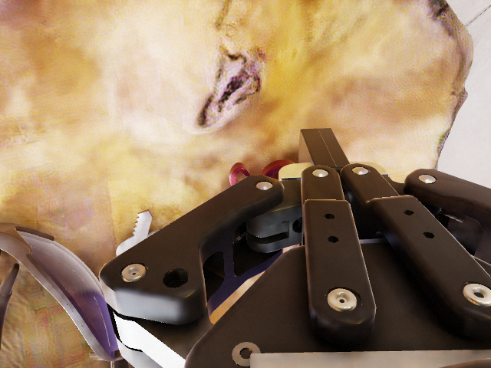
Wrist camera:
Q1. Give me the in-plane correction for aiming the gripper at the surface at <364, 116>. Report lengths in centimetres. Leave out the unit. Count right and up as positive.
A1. (2.2, 1.1)

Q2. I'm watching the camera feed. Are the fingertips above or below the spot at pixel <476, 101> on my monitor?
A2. below

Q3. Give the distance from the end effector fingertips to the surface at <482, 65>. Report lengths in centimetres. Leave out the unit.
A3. 12.5

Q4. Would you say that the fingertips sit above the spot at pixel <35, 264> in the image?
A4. yes

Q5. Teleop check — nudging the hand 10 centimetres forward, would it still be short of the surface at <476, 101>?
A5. no

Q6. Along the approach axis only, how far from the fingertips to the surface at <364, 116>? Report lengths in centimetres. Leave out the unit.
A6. 1.0

